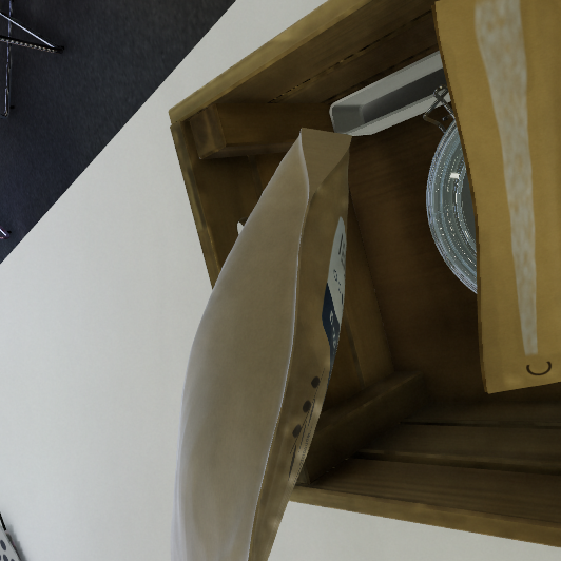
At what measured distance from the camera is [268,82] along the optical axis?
285 mm

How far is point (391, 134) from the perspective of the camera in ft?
1.23

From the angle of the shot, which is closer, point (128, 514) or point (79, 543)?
point (128, 514)

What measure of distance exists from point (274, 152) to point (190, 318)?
0.25 m

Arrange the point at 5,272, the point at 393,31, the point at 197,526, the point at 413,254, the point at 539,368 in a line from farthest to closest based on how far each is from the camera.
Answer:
the point at 5,272 → the point at 413,254 → the point at 393,31 → the point at 539,368 → the point at 197,526

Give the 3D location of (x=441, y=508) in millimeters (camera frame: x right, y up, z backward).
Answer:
(66, -96, -251)

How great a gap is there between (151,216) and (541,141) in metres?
0.42

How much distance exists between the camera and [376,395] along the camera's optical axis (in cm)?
35.6

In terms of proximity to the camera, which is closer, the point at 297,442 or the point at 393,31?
the point at 297,442

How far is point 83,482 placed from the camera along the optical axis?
783mm

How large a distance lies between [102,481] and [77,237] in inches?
13.11

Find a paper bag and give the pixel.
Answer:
(286, 370)

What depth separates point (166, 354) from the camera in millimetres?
588

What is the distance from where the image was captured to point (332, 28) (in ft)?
0.80

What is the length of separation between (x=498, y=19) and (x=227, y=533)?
17.1cm

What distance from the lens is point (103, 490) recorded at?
0.75 metres

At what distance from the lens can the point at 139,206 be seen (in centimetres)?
56.6

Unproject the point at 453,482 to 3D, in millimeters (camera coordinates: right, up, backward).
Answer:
(77, -92, -273)
